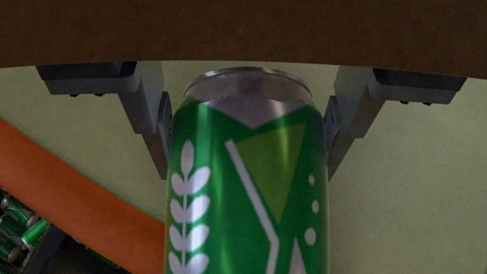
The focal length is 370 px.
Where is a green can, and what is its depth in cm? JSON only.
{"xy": [224, 225], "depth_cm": 11.0}
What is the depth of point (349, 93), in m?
0.118
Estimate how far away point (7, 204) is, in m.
0.893
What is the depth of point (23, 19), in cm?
6.9
